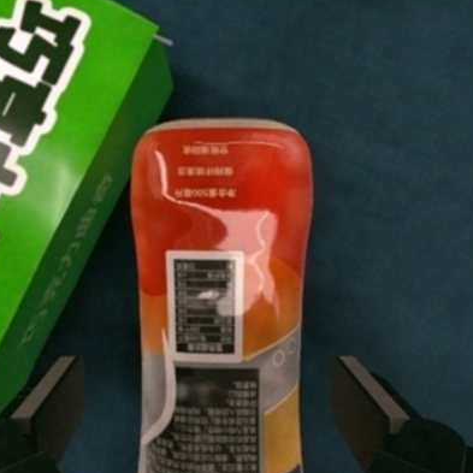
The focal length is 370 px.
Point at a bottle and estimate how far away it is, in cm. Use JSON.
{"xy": [237, 187], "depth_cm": 10.7}
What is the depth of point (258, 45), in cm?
17.2
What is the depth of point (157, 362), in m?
0.113
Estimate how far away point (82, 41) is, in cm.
11.5
